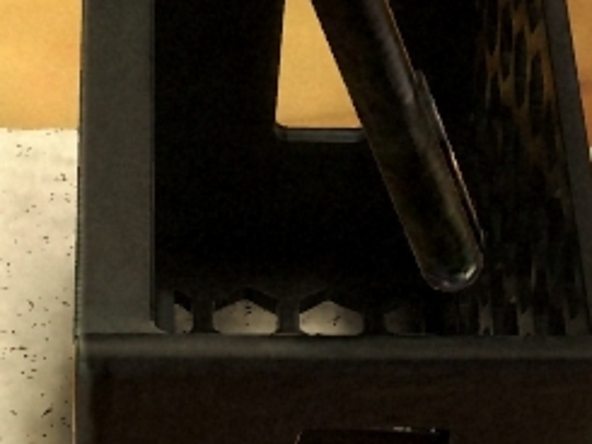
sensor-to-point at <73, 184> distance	21.9 inches
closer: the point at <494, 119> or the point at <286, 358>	The point at <286, 358>
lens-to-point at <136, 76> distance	15.9 inches
